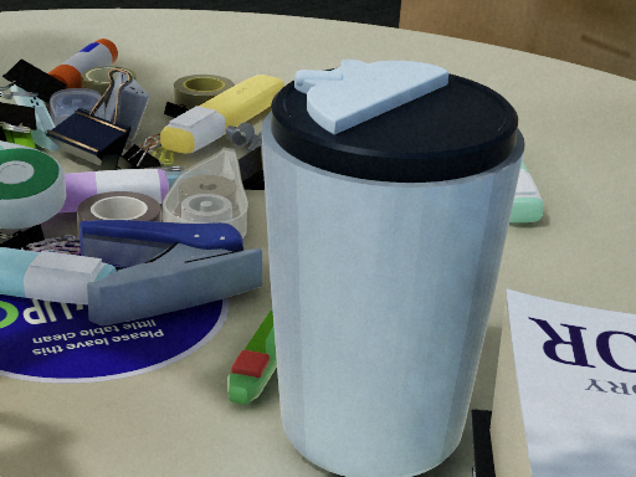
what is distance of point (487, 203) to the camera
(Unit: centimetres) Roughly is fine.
Approx. 44 cm.
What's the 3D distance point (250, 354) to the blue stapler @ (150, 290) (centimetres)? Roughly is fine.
Approx. 7 cm.
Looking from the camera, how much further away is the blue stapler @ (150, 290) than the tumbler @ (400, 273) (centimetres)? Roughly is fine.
Approx. 15 cm.
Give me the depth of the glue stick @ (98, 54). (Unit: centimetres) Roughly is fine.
Approx. 85 cm.
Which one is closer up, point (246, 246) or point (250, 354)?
Point (250, 354).
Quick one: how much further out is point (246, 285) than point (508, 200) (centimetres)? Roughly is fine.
Approx. 16 cm.
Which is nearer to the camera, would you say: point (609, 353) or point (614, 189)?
Point (609, 353).
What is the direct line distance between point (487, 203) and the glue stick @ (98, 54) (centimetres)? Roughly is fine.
Approx. 47 cm.
